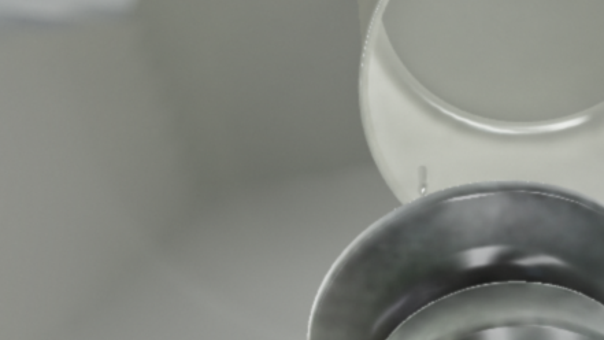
- Please give distance of point <455, 283> from point <375, 289>. (in inches)
- 0.5 in
- Is point <375, 289> less than 4.7 in from the camera? (Y/N)
- N
- Give an estimate of the distance between point <445, 203> and point <360, 240>. (in inches)
- 0.6 in
- How far from the camera would you say point <601, 222> is in inches?
- 6.9 in
